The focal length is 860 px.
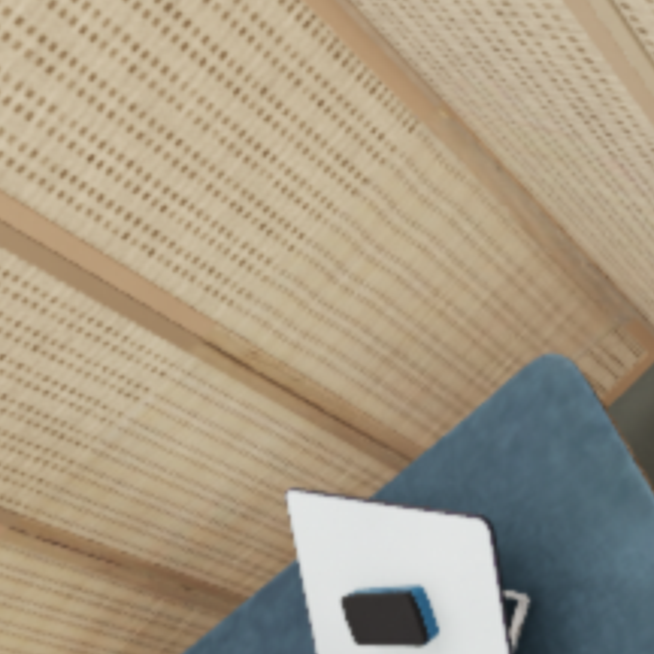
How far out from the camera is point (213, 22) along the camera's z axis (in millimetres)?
1121

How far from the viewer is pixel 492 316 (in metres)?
1.51

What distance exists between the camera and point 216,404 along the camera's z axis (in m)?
1.45

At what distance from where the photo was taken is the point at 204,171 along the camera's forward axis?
122.0cm

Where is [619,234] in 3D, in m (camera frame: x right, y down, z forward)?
(0.437, -0.137, 1.245)

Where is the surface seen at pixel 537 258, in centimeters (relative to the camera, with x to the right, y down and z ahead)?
(37.0, -11.8, 147.4)

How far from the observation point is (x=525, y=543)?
2.998 ft

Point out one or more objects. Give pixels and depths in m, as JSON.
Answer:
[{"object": "small whiteboard", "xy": [440, 552], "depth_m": 0.793}]

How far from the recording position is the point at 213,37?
1.13m

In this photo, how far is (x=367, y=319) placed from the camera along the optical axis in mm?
1434

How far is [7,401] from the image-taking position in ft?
4.46
